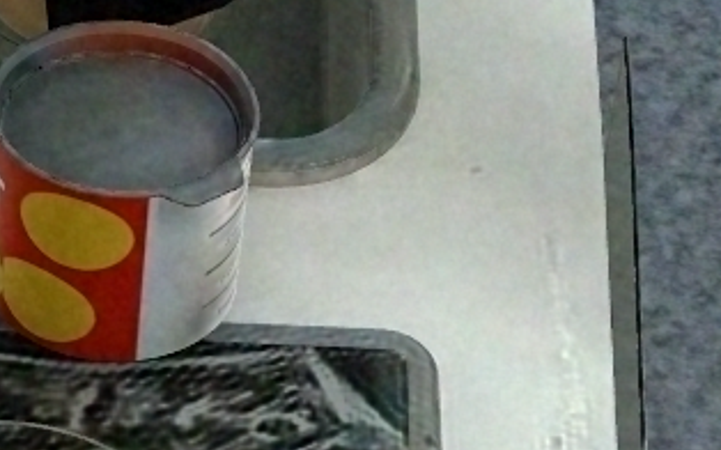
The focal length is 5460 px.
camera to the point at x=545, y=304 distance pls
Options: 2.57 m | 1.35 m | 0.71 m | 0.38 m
1.35 m

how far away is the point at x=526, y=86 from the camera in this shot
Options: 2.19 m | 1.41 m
1.41 m

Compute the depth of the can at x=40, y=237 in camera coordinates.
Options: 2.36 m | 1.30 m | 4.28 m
1.30 m

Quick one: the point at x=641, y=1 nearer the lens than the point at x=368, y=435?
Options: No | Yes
No

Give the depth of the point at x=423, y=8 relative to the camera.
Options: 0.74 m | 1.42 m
1.42 m

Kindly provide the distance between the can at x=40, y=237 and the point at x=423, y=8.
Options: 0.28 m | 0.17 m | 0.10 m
0.17 m

